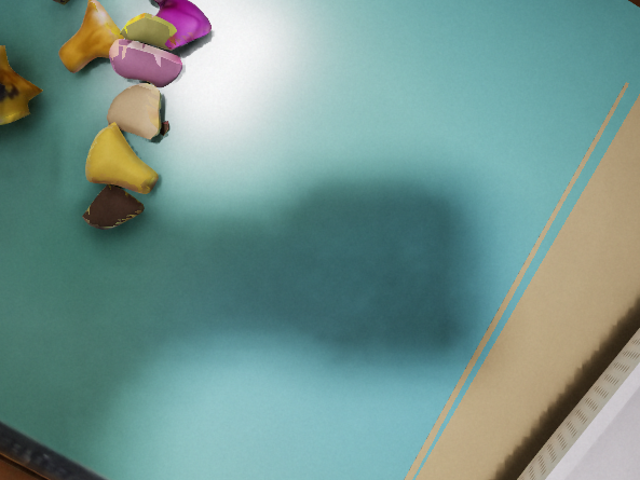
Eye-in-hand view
**Question:** What's the straight distance from the purple rounded chunk at pixel (x=144, y=68) over to the orange flared scrap at pixel (x=91, y=46) in inches? Answer in JSON.
**Answer:** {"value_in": 0.6}

**Question:** Would you mind estimating how wide the yellow flared scrap at pixel (x=131, y=175) is in inches? Answer in JSON.
**Answer:** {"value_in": 0.7}

**Question:** depth from camera for the orange flared scrap at pixel (x=91, y=46)
(Unit: inches) Answer in JSON.
**Answer:** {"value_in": 8.9}

